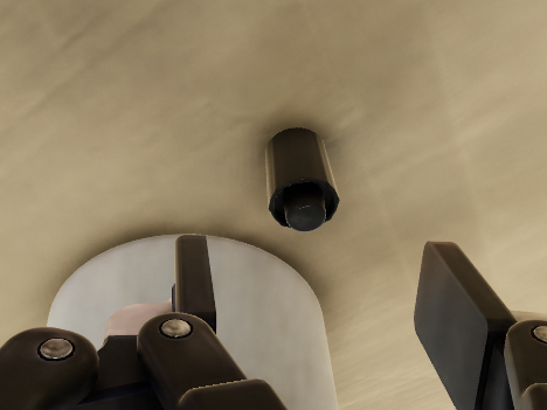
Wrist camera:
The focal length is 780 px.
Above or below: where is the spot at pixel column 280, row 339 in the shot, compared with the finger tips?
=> below
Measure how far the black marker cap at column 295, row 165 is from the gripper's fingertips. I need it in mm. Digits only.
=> 35
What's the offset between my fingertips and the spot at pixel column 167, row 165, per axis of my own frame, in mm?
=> 32 to the left, 8 up, 52 forward
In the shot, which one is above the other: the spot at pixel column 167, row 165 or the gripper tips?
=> the spot at pixel column 167, row 165
